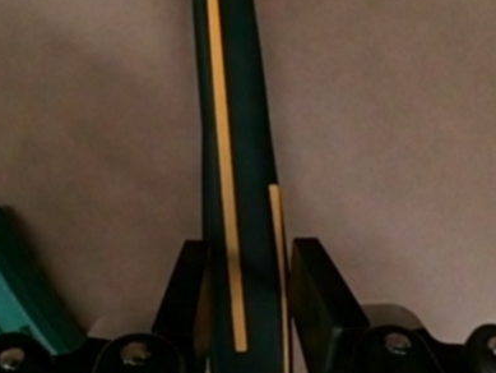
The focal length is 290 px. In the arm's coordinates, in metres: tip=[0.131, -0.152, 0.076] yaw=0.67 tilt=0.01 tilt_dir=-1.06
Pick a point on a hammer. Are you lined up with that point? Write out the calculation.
Hammer: at (248, 213)
Where the gripper would land: (249, 266)
Offset right in the picture ~ 0.000 m
Offset up in the picture ~ 0.014 m
Picture right, in the arm's axes = (cos(yaw), sin(yaw)) = (cos(0.67), sin(0.67)) = (0.784, 0.621)
Picture up, in the arm's axes = (-sin(yaw), cos(yaw)) = (-0.621, 0.784)
Move = offset right * picture right + offset up * picture up = 0.000 * (0.784, 0.621) + 0.014 * (-0.621, 0.784) = (-0.009, 0.011) m
Target = tip + move = (0.131, -0.152) + (-0.009, 0.011) = (0.122, -0.141) m
Length of the move = sqrt((-0.009)**2 + 0.011**2) = 0.014 m
Lined up (within 0.02 m)? 0.014 < 0.02, so yes
